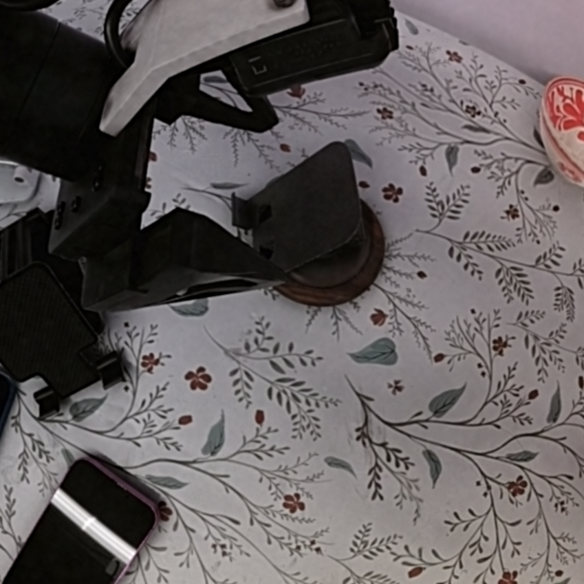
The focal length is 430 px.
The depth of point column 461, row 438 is 271 millimeters.
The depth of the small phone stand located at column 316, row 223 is 246 millimeters.
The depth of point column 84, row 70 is 114 millimeters.
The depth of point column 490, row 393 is 281 millimeters.
